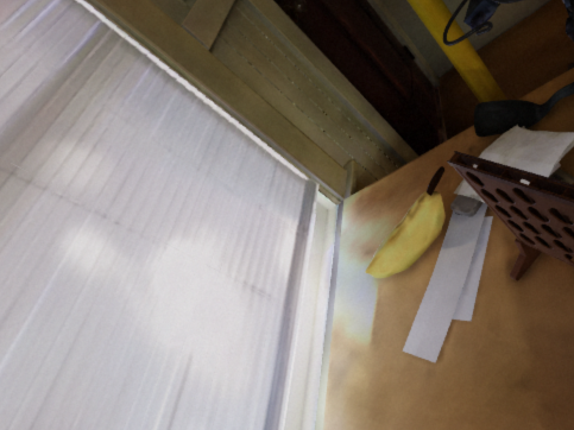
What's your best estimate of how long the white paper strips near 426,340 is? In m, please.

0.261 meters.

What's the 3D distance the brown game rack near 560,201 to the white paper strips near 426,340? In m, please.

0.369 meters or so.

